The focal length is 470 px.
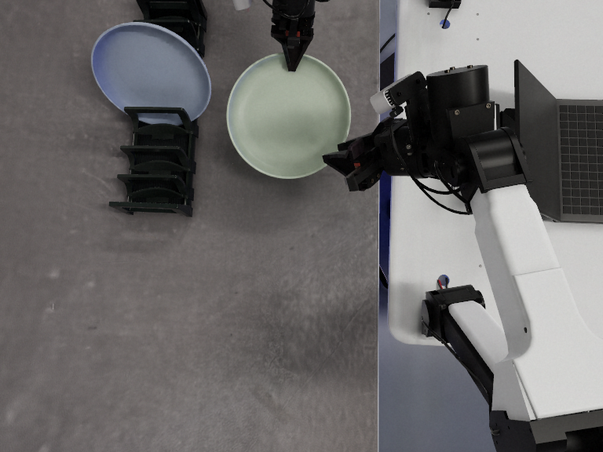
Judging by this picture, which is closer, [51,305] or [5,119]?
[51,305]

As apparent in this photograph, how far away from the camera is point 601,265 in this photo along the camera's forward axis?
78.6 cm

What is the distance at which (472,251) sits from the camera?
31.59 inches

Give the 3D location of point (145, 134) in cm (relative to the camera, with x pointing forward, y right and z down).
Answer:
(84.7, -28.3, -16.6)

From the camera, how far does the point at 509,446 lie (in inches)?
15.60

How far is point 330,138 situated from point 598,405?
530 mm

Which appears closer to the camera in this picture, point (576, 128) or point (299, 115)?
point (299, 115)

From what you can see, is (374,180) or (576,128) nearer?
(374,180)

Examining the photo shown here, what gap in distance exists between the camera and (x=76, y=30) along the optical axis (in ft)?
2.961

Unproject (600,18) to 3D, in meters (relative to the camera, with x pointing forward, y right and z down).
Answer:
(0.854, 0.546, -0.380)

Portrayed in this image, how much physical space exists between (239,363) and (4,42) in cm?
76.2

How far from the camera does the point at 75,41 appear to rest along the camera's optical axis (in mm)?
899

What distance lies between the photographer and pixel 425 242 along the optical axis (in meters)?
0.809

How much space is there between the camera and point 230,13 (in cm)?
89.4

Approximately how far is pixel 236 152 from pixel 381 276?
743 mm

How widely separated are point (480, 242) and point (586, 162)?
1.628ft

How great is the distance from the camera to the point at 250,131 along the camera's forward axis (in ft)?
2.502
